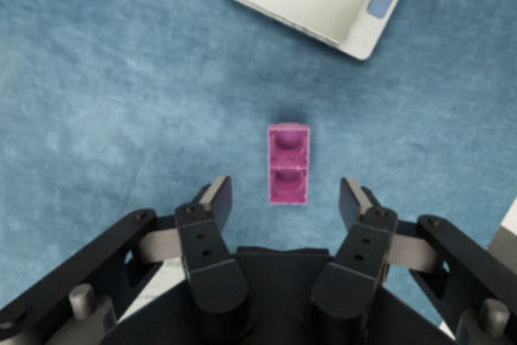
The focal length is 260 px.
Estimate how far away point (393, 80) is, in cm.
21.8
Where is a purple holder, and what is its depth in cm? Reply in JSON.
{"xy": [280, 180], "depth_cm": 24.5}
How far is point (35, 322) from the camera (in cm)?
6.1
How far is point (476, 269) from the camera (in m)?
0.077
